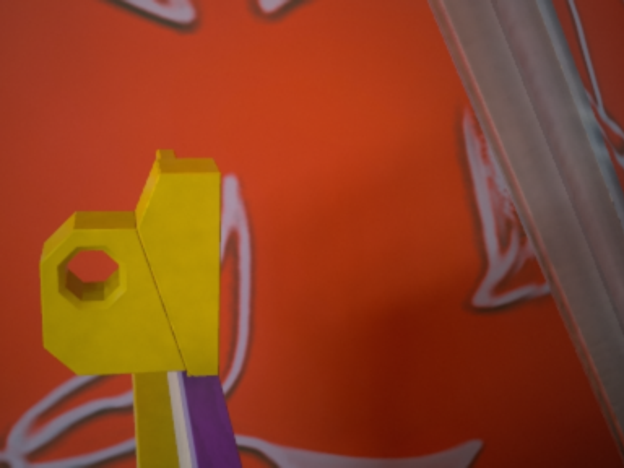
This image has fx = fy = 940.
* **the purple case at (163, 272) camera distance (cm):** 17.0
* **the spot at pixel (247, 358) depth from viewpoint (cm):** 40.1
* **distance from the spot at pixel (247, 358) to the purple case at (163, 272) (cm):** 23.6
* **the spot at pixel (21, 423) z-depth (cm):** 40.1
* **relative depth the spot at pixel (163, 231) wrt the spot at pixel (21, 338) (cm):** -22.1
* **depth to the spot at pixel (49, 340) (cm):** 16.9
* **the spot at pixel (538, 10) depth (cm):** 33.5
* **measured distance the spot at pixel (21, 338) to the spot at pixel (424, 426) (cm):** 17.8
